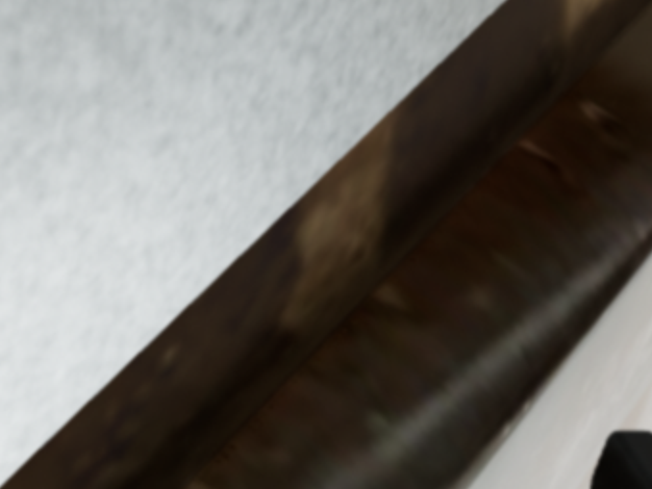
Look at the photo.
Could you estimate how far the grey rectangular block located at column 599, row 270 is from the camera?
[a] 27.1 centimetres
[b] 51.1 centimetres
[a] 27.1 centimetres
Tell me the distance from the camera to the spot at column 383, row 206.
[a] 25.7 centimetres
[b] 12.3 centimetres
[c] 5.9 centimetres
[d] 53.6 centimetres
[a] 25.7 centimetres
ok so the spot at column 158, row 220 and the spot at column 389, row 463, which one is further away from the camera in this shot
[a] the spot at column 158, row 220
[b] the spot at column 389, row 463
[b] the spot at column 389, row 463
